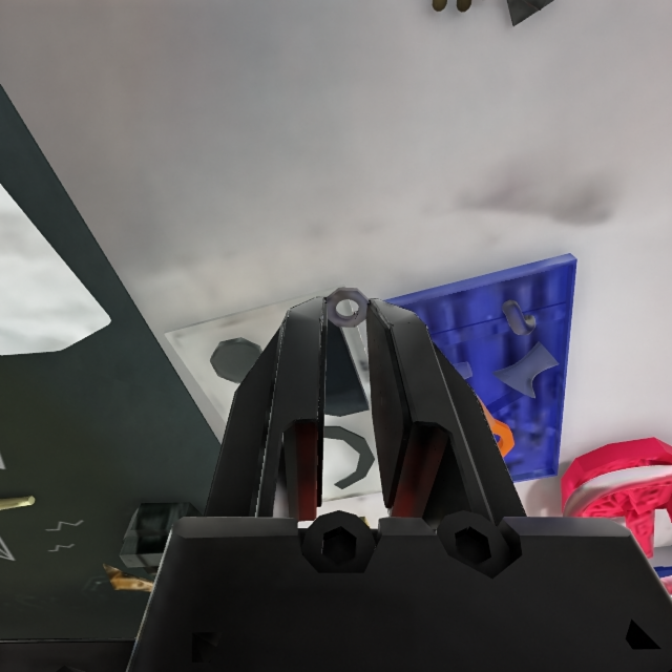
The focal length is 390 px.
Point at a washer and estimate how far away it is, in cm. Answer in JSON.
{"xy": [341, 319], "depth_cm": 10.8}
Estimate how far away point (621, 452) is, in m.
0.20
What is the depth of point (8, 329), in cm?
15.0
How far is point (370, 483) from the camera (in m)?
0.21
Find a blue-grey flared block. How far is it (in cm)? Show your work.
Location: (520, 381)
Opposite edges: (511, 387), (549, 352)
Size in the image = sqrt((549 - 511)**2 + (387 - 352)**2) = 52 px
True size ~ 1.9 cm
Distance = focal length * true size / size in the image = 390 * 1.9 / 52 = 14.2 cm
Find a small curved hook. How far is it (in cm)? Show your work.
Location: (520, 323)
Opposite edges: (502, 306), (532, 330)
Size in the image = sqrt((532 - 502)**2 + (330 - 306)**2) = 38 px
True size ~ 1.4 cm
Distance = focal length * true size / size in the image = 390 * 1.4 / 38 = 14.4 cm
